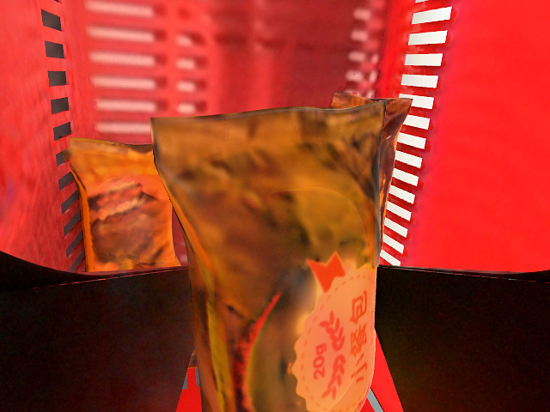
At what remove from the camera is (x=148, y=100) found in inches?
10.02

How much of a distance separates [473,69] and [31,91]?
0.814 ft

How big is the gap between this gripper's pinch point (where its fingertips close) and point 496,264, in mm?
175

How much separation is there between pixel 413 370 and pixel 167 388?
54 millimetres

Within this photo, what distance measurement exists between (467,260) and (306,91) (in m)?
0.169

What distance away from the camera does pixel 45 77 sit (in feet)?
0.610

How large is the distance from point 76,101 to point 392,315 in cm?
23.1

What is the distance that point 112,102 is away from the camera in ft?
0.813

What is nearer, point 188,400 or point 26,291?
point 26,291

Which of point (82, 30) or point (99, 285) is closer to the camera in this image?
point (99, 285)

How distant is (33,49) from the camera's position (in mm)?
171

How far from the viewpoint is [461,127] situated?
24.1 cm

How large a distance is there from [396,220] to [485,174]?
0.086 meters

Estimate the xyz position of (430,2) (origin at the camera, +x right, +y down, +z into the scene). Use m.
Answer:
(0.109, -0.144, 0.258)

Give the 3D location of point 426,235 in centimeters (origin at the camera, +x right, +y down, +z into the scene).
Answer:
(11.3, 2.2, 27.4)

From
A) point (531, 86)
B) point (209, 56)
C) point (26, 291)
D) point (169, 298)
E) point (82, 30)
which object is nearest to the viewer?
point (26, 291)

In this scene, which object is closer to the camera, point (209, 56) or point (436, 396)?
point (436, 396)

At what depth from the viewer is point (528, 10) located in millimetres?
200

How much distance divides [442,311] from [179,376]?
6.2 cm

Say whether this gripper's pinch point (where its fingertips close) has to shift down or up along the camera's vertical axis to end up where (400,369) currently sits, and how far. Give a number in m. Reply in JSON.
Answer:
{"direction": "down", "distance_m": 0.017}

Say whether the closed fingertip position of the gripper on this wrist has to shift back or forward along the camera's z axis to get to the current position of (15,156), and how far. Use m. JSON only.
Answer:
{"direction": "forward", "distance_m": 0.042}

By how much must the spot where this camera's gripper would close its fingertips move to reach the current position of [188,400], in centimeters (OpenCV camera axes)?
(-6.6, 12.0, 15.2)

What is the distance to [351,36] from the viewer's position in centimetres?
28.6

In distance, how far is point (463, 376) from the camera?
0.201ft

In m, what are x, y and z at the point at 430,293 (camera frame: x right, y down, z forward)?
(0.030, 0.017, 0.072)

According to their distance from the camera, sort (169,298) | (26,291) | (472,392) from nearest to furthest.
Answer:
(26,291), (472,392), (169,298)

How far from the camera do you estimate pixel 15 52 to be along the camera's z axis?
15.5 cm
